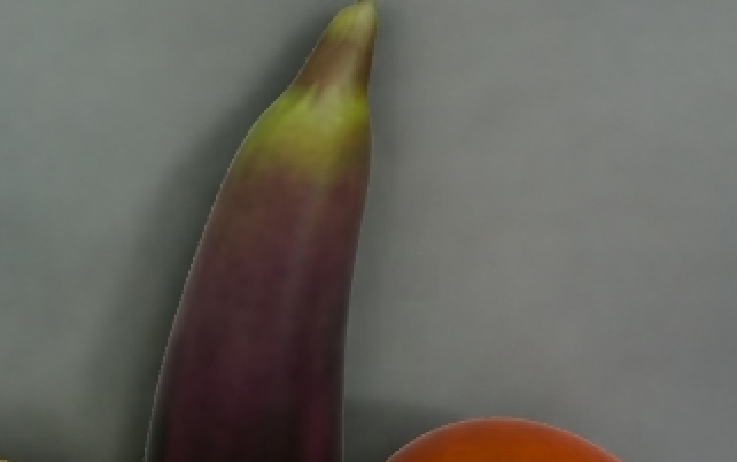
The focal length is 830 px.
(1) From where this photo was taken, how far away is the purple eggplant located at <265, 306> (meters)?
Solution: 0.16
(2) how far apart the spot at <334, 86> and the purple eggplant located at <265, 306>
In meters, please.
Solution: 0.05
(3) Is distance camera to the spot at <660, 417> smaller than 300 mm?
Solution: yep
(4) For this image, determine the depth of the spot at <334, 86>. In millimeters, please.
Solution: 168
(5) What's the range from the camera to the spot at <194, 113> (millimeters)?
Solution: 187
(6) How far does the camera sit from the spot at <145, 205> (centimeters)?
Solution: 19
